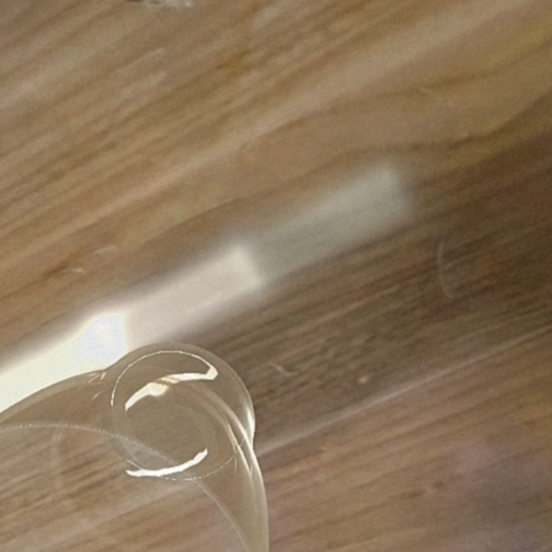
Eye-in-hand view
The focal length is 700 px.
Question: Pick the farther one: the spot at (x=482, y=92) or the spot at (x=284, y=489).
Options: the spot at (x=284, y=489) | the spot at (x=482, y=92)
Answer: the spot at (x=284, y=489)

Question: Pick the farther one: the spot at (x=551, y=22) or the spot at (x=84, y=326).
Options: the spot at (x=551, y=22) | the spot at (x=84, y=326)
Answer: the spot at (x=84, y=326)

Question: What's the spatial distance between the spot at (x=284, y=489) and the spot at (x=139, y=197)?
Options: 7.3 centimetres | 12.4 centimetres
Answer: 12.4 centimetres

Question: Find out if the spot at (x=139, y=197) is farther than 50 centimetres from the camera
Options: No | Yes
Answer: No

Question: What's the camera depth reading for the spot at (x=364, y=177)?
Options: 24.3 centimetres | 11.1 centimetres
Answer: 24.3 centimetres

